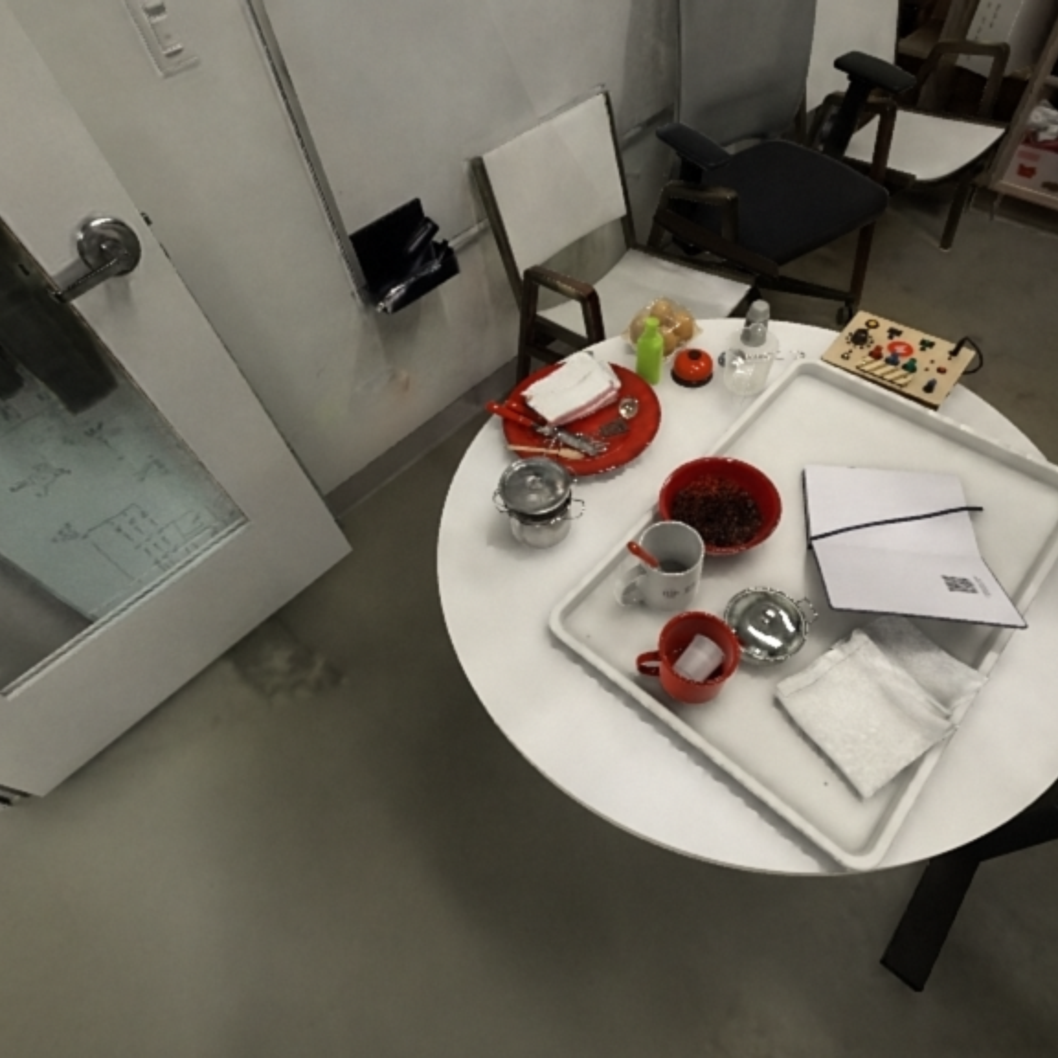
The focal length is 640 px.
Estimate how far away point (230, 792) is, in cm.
150.7
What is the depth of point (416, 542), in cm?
186.4
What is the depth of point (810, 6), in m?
1.74
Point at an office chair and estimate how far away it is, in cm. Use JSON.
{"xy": [807, 204], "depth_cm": 180.6}
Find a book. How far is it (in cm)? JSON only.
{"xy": [866, 559], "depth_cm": 83.6}
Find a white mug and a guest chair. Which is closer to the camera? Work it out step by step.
White mug: pixel (687, 542), depth ≈ 83.8 cm
Guest chair: pixel (899, 149), depth ≈ 213.0 cm
Compare the depths: 83.8 < 213.0
Answer: white mug
